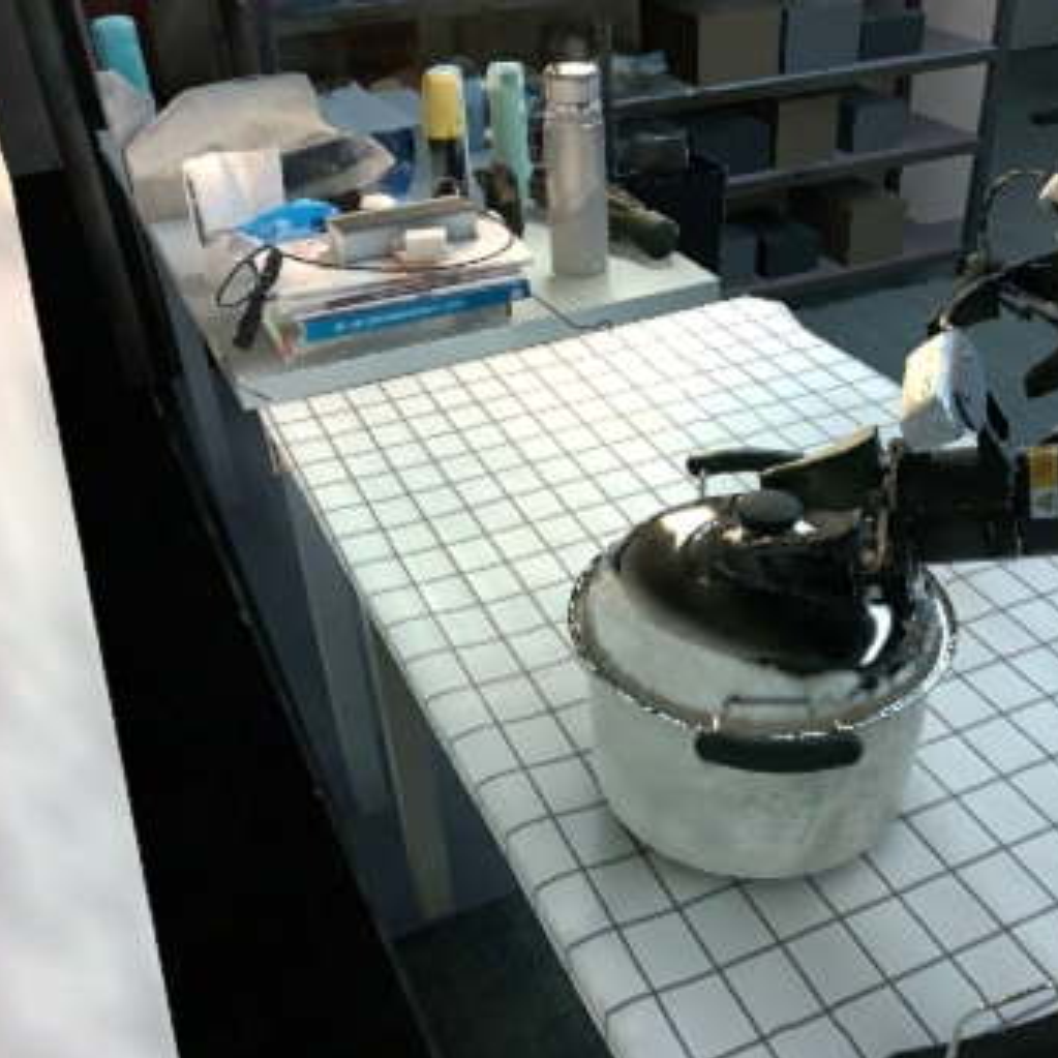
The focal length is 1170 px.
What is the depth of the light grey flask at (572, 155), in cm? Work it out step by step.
Real size: about 24.6 cm
Endpoints: (563, 62), (586, 279)
Size in pixels = sqrt((586 - 563)^2 + (279 - 62)^2) = 218 px
Depth = focal length * real size / size in pixels = 1170 * 24.6 / 218 = 132.0 cm
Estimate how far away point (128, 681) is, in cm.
204.2
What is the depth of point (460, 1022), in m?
1.476
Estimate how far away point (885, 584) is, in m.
0.570
